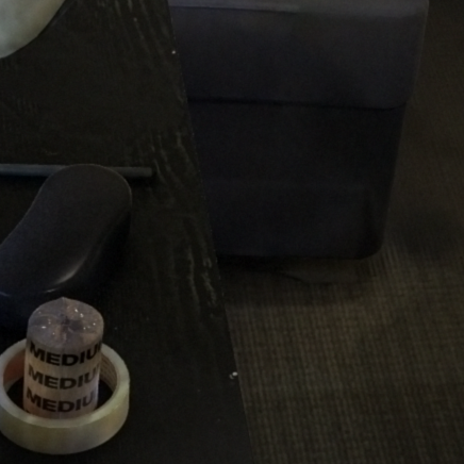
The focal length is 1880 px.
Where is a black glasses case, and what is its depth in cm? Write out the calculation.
Location: (39, 264)
Edge pixels: (20, 221), (101, 280)
Size in the image = √((101 - 20)² + (280 - 221)²) = 100 px
Actual size ≈ 7.4 cm
Distance from the camera = focal length · actual size / size in the image = 1880 · 7.4 / 100 = 139.1 cm
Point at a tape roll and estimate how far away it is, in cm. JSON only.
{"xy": [48, 432], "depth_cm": 123.2}
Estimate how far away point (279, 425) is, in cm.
231.0
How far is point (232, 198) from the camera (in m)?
2.46
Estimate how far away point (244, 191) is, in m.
2.46
